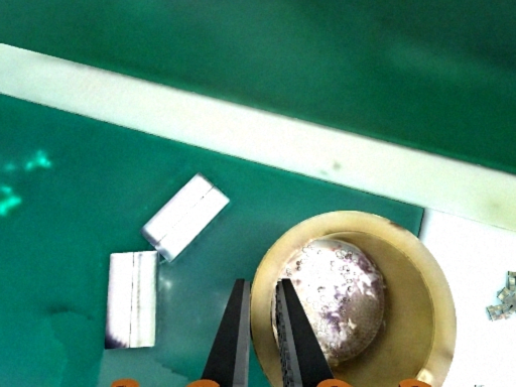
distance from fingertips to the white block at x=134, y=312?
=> 11.6 cm
